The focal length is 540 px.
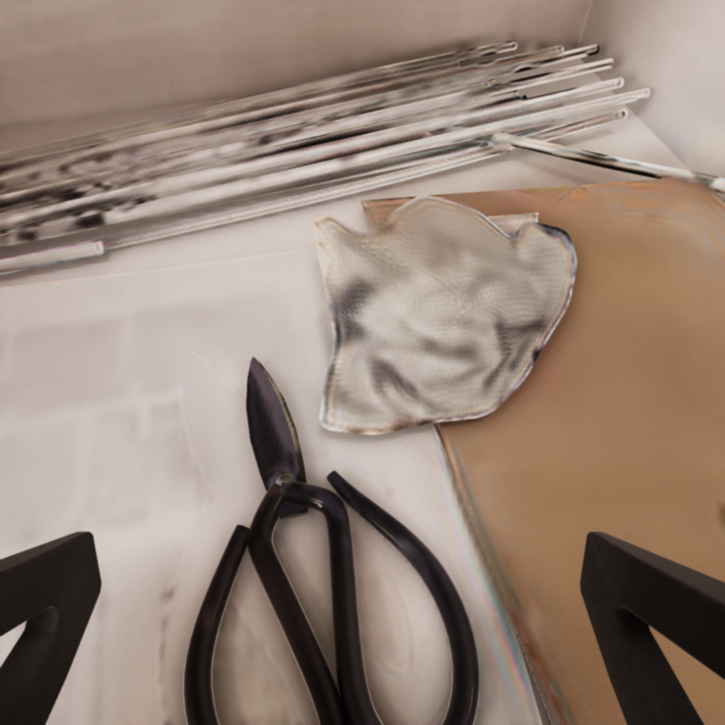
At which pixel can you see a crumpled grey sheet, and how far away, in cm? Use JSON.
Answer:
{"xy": [419, 298], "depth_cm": 20.1}

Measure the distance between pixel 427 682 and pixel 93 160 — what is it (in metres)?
0.306

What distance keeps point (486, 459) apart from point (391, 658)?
7.4 centimetres

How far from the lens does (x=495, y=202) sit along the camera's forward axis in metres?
0.286

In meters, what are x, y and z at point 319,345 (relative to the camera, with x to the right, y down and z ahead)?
(-0.020, -0.008, 0.245)

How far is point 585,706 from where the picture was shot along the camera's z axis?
0.150 m

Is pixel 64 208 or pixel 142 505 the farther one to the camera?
pixel 64 208

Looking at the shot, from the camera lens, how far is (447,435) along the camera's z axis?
0.207 meters

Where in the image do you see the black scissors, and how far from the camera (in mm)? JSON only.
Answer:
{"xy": [272, 464], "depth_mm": 203}

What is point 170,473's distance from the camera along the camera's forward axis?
21.0 centimetres

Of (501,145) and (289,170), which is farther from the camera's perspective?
(501,145)

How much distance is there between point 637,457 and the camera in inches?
7.72

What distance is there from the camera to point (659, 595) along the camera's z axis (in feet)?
0.270

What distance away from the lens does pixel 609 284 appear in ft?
0.810

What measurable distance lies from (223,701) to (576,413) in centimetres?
15.9

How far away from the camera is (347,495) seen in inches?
7.66

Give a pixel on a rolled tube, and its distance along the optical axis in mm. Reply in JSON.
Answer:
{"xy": [263, 183], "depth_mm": 297}

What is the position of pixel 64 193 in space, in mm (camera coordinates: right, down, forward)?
(-164, -93, 294)

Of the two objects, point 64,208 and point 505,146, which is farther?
point 505,146

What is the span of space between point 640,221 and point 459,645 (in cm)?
21.9
